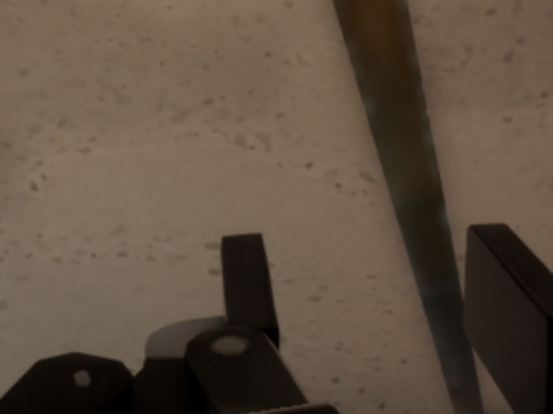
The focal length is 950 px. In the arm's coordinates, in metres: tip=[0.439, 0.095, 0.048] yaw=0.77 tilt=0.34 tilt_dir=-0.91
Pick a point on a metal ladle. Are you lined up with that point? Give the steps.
Metal ladle: pixel (382, 62)
Going straight down, the gripper lands at: (312, 8)
Offset right in the image ≈ 0.020 m
Offset up in the image ≈ -0.015 m
Image right, in the arm's axes = (cos(yaw), sin(yaw)) = (cos(0.77), sin(0.77)) = (0.718, 0.696)
Image up, in the arm's axes = (-sin(yaw), cos(yaw)) = (-0.696, 0.718)
Move = offset right × image right + offset up × image up = 0.020 × (0.718, 0.696) + (-0.015) × (-0.696, 0.718) = (0.025, 0.003) m
New position = tip + move = (0.439, 0.095) + (0.025, 0.003) = (0.464, 0.098) m
Length of the move = √(0.025² + 0.003²) = 0.025 m
Lined up (within 0.02 m)? 0.025 ≥ 0.02, so no
